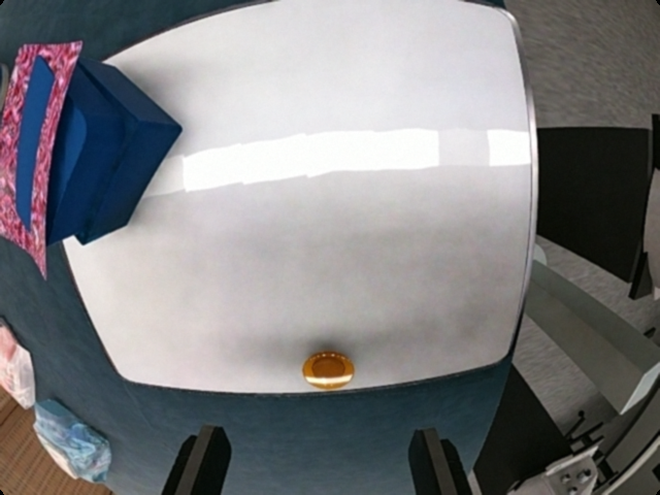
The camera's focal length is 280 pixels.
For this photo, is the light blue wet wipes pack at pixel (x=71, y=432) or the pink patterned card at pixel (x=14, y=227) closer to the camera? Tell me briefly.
That would be the pink patterned card.
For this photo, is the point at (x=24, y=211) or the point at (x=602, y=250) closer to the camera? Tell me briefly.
That would be the point at (x=24, y=211).
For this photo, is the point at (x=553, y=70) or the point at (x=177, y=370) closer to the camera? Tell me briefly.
That would be the point at (x=177, y=370).
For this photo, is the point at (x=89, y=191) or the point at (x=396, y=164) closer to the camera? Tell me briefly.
That would be the point at (x=89, y=191).
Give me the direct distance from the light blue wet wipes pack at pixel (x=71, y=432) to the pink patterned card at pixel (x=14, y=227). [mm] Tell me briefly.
Close to 330 mm.
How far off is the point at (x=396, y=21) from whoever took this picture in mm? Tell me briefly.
99 mm or so.
